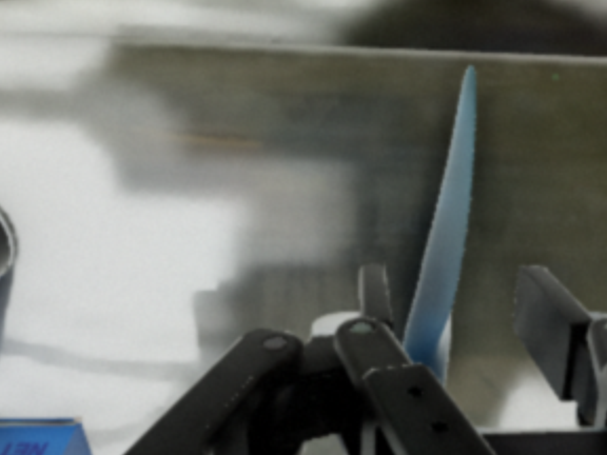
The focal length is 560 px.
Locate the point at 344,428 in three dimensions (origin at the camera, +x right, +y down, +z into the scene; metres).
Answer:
(0.010, 0.042, 0.119)

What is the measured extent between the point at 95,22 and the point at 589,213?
160 millimetres

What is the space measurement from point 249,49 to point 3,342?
0.438ft

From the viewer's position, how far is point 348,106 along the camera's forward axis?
0.512 ft

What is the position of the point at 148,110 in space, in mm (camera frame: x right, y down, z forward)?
(-42, -33, 160)

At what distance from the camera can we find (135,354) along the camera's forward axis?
0.682ft

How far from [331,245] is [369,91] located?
51mm

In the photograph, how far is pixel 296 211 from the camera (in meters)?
0.172

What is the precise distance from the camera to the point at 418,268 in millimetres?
181

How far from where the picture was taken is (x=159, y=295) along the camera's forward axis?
0.193 metres

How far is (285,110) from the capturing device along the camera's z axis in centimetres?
15.8

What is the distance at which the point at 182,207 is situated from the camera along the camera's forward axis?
6.85 inches

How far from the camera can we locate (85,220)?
179 millimetres

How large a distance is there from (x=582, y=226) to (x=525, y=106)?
0.046 m

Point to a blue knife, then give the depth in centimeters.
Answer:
(428,342), 17.7 centimeters
